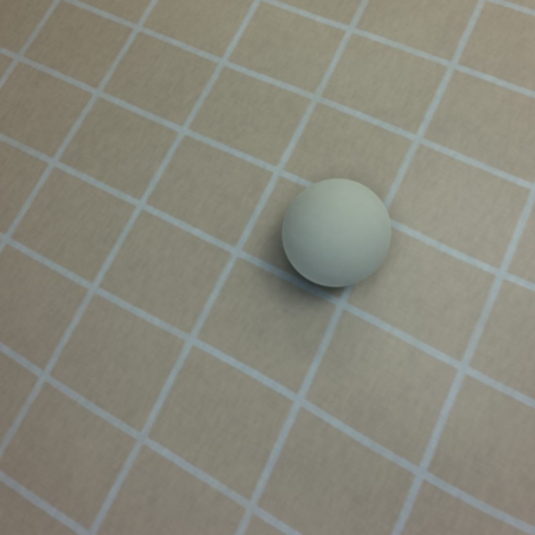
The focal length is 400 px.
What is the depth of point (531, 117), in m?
0.17
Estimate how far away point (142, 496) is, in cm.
15.4
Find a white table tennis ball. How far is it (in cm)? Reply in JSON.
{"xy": [342, 219], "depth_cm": 12.9}
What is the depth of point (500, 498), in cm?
14.5
